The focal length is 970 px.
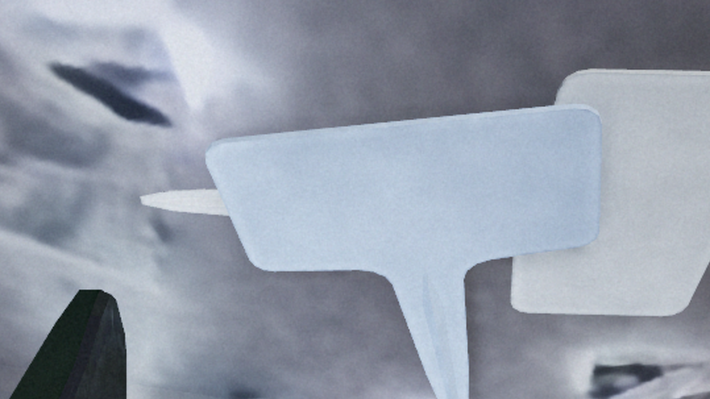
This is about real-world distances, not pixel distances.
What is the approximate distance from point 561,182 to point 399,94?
31 millimetres

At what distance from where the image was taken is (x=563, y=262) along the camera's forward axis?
0.174 m

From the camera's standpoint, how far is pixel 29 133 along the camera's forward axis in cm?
15.2

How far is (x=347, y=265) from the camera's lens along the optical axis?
0.173 meters

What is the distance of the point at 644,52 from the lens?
0.447ft

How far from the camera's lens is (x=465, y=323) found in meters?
0.186

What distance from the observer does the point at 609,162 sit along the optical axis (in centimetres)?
15.3

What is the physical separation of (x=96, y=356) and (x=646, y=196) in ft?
0.299

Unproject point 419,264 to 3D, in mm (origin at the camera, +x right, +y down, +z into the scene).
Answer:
(11, 11, 171)

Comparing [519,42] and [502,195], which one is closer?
[519,42]

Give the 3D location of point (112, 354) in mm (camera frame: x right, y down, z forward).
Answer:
(-32, 21, 129)

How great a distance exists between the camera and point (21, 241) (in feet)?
0.571

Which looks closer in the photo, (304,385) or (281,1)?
(281,1)

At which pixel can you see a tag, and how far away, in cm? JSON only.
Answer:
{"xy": [470, 196], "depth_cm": 15.7}

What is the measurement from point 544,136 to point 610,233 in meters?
0.031

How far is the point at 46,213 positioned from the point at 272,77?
2.07 inches

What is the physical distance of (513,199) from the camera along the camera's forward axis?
15.7 cm

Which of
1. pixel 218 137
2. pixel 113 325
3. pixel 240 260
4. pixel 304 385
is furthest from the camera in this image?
pixel 304 385
